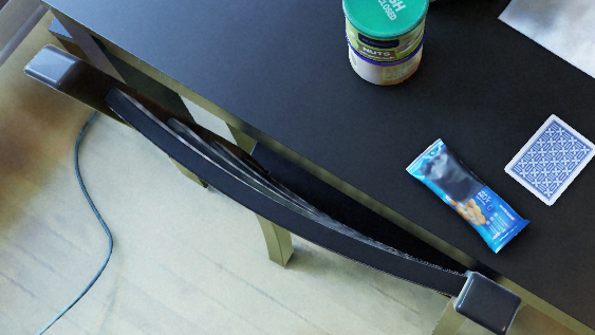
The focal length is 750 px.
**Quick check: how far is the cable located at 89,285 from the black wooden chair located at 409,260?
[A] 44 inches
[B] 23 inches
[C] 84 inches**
A

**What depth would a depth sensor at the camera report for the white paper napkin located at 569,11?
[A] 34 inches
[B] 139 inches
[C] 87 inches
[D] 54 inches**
A

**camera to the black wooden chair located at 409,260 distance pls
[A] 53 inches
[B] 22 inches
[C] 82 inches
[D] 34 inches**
B

